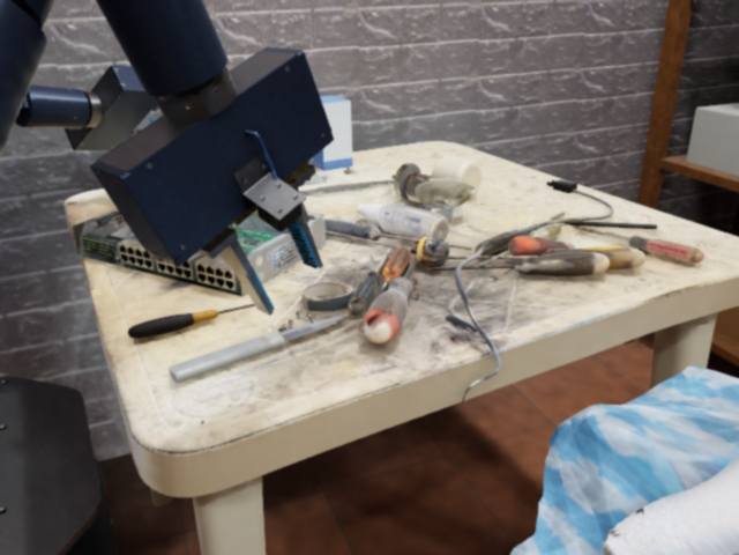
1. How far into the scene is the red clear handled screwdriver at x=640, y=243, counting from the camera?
I'd say 0.813 meters.
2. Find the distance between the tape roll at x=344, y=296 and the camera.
Approximately 0.691 meters.
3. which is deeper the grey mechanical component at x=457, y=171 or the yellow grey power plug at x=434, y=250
The grey mechanical component is farther.
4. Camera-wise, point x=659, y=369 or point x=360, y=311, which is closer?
Point x=360, y=311 is in front.
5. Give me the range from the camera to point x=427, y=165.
About 1.233 meters.
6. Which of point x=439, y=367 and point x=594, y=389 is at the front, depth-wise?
point x=439, y=367
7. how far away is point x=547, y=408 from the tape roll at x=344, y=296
Around 1.118 meters.
